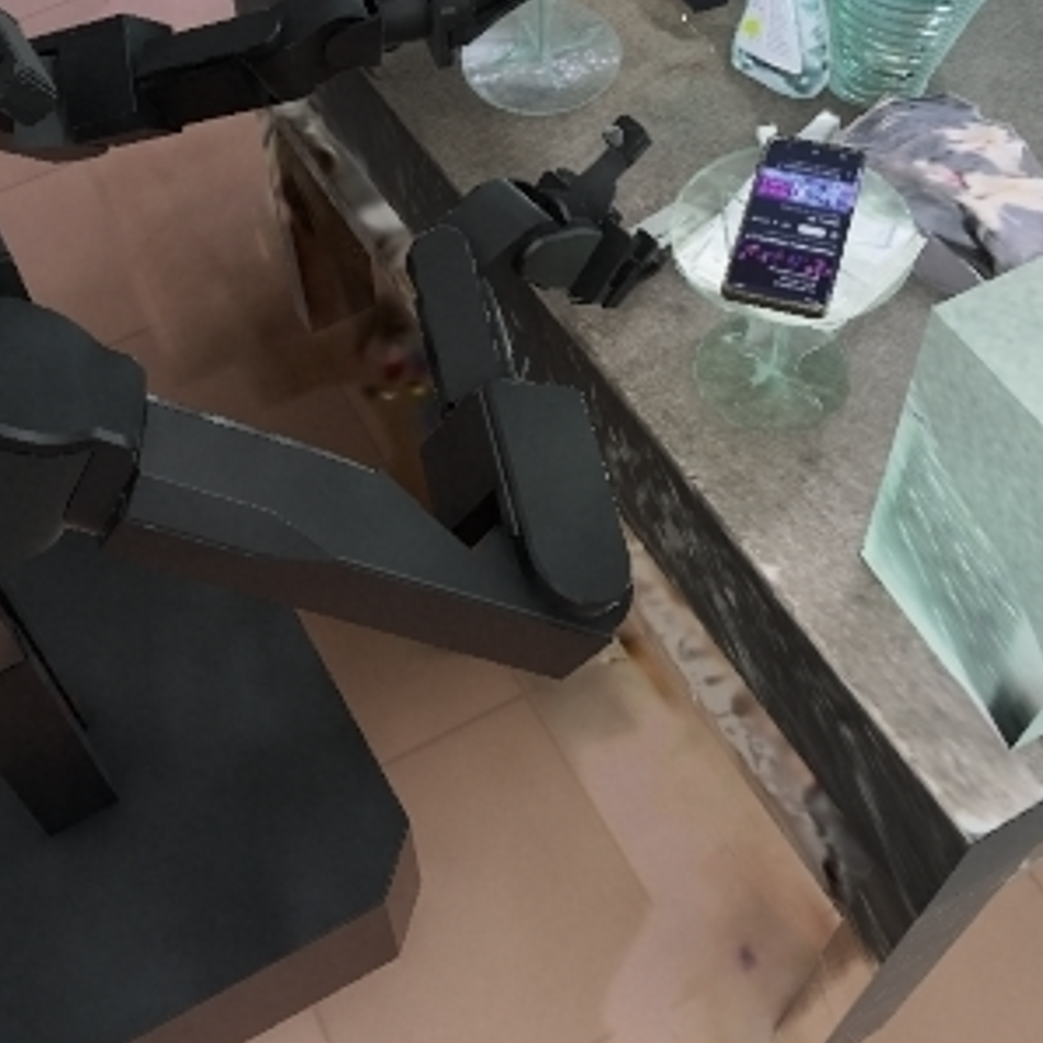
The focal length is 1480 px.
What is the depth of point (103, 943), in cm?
150.1
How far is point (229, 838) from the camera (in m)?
1.553
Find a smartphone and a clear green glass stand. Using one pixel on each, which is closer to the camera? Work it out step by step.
Smartphone: at (778, 211), depth ~ 103.7 cm
Clear green glass stand: at (551, 36), depth ~ 138.4 cm
Depths: 103.7 < 138.4
Closer: smartphone
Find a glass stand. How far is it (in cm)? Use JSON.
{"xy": [785, 358], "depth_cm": 115.0}
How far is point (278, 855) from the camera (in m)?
1.538
